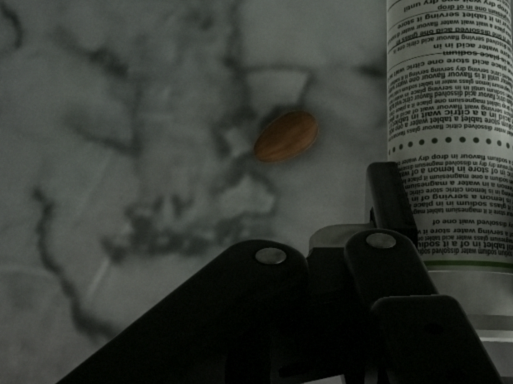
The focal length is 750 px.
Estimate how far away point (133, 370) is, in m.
0.092
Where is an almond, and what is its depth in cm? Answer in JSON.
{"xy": [292, 124], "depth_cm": 21.6}
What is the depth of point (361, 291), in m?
0.112
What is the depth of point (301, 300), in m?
0.117
